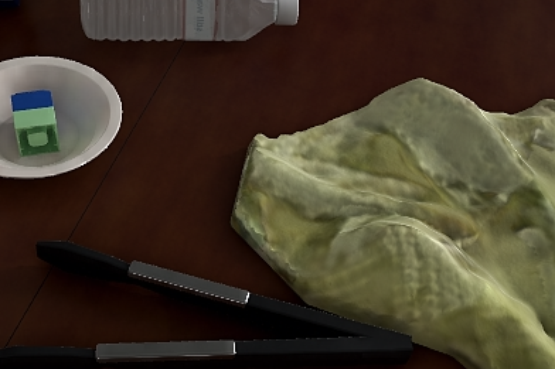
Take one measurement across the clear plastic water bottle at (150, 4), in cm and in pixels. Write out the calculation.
Actual span: about 17.4 cm
Opposite edges: (80, 4), (277, 4)
Span in the image = 277 - 80 = 197 px
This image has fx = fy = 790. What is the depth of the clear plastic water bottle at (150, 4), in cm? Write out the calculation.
Distance from the camera = focal length * actual span / span in the image = 790 * 17.4 / 197 = 69.8 cm
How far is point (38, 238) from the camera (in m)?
0.58
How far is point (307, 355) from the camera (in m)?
0.51
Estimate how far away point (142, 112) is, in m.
0.67
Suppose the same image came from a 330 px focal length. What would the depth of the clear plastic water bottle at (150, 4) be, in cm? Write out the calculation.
Distance from the camera = focal length * actual span / span in the image = 330 * 17.4 / 197 = 29.1 cm
